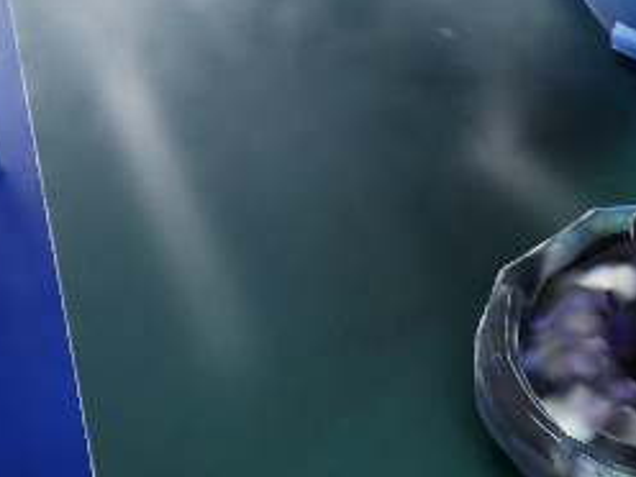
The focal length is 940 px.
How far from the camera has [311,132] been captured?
164mm

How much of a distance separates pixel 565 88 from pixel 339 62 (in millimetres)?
47

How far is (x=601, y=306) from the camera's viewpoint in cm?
9.8

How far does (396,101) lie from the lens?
0.554 ft

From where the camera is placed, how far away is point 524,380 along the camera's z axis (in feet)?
0.29

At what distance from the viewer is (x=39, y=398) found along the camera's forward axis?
1.32m

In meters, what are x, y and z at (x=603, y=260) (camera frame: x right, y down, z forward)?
(0.033, 0.003, 0.105)

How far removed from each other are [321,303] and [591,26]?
0.314 ft

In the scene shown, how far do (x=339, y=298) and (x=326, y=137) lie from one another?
0.150 feet

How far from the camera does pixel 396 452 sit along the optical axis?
99mm

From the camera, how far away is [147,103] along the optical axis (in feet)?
0.61

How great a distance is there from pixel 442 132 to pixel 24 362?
1319 mm

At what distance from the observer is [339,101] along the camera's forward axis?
0.566ft

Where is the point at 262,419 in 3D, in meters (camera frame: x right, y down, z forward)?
(-0.006, 0.020, 0.108)

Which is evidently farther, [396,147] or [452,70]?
[452,70]

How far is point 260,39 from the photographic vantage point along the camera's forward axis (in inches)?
8.03

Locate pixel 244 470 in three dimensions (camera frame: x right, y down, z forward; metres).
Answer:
(-0.007, 0.024, 0.102)

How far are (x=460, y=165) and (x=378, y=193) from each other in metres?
0.01

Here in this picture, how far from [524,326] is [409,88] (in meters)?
0.08
